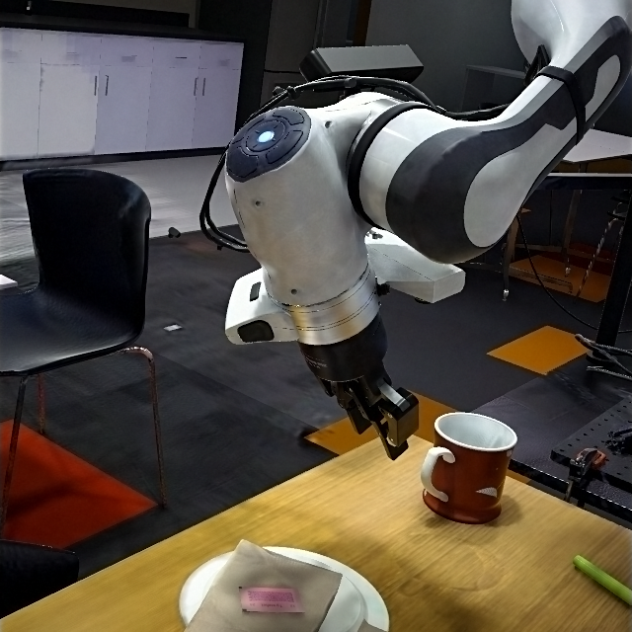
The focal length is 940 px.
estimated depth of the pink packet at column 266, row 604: 0.826 metres
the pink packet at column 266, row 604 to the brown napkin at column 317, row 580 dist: 0.068 metres
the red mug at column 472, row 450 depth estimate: 1.009 metres
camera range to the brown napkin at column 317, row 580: 0.877 metres
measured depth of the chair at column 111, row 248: 2.296 metres
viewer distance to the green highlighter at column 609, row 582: 0.946 metres
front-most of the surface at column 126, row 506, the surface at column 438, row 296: The surface at column 438, row 296
